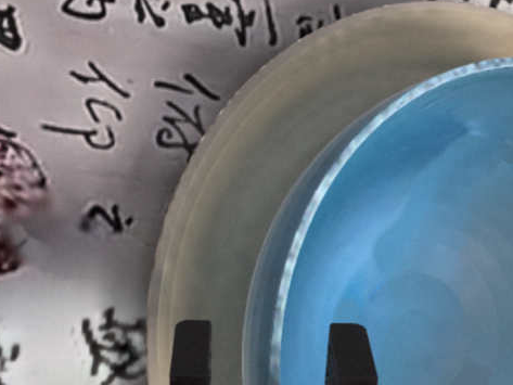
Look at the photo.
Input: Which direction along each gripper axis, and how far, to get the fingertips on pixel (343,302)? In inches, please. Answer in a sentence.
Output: It's 1.0 inches to the right, 1.3 inches down and 2.6 inches forward.
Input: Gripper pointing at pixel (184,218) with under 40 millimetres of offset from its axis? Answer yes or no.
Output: yes
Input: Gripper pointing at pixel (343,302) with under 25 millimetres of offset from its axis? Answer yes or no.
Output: no
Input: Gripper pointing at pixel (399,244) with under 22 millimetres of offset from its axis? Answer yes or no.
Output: no
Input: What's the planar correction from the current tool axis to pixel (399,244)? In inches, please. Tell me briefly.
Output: Shift 1.8 inches to the right and 0.8 inches down.
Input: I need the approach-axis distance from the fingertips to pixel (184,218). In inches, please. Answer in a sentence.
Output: Only counting the approach direction, pixel (184,218) is forward of the fingertip plane by 2.2 inches.
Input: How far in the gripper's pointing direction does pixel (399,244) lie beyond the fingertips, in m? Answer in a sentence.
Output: Pixel (399,244) lies ahead of the gripper tips, along the gripper axis, by 0.080 metres.
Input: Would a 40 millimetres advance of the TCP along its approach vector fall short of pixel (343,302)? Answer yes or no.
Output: yes
